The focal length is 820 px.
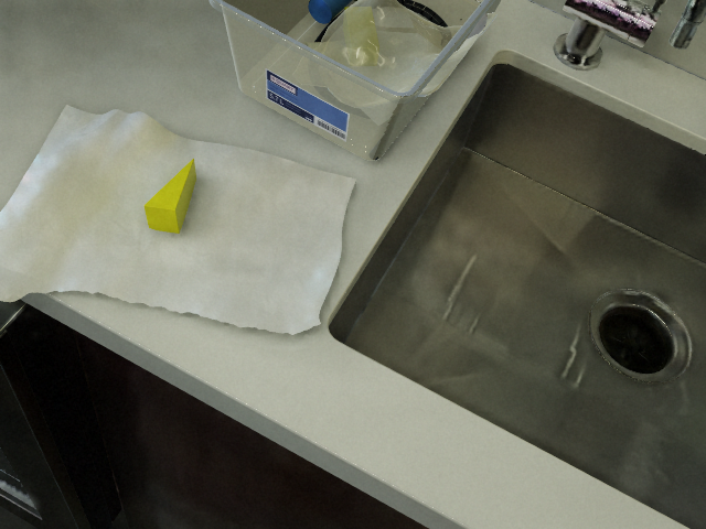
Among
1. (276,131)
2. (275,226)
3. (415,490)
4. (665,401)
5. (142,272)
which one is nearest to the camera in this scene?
(415,490)

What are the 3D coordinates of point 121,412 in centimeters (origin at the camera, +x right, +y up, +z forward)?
(-23.9, -15.4, 84.8)

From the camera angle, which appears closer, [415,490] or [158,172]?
[415,490]

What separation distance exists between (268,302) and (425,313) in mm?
265

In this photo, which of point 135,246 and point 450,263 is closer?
point 135,246

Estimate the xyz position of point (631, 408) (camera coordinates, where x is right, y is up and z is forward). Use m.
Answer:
(0.290, -0.150, 0.853)

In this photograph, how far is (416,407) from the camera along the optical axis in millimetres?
631

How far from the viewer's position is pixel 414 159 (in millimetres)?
771

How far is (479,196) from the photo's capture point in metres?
0.975

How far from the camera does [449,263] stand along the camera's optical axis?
0.915 m

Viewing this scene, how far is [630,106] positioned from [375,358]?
1.237 feet

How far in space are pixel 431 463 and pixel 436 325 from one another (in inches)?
10.84

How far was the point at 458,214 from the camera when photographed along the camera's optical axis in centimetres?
95.5

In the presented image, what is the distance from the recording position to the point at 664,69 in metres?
0.899

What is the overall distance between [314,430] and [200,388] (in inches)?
3.77

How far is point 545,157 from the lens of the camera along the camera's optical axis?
3.166ft

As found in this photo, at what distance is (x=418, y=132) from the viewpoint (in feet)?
2.595
